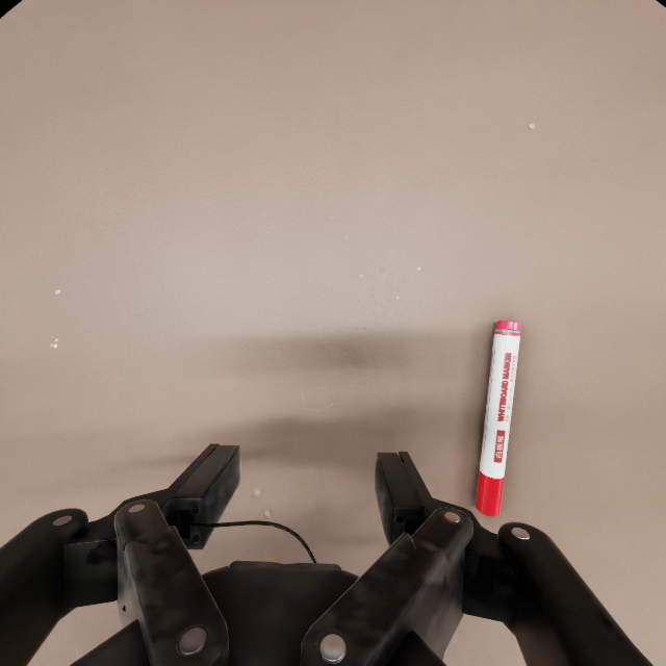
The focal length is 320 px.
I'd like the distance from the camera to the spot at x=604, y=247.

Somewhere near 23.4cm.

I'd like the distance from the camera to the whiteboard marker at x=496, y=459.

Somewhere near 22.7cm.

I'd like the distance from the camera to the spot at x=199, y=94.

Somewhere near 22.7cm.

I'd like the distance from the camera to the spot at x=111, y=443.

Somewhere near 24.3cm.

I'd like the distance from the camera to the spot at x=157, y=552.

Somewhere near 8.1cm.

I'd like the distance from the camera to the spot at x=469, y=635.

Somewhere near 25.4cm.

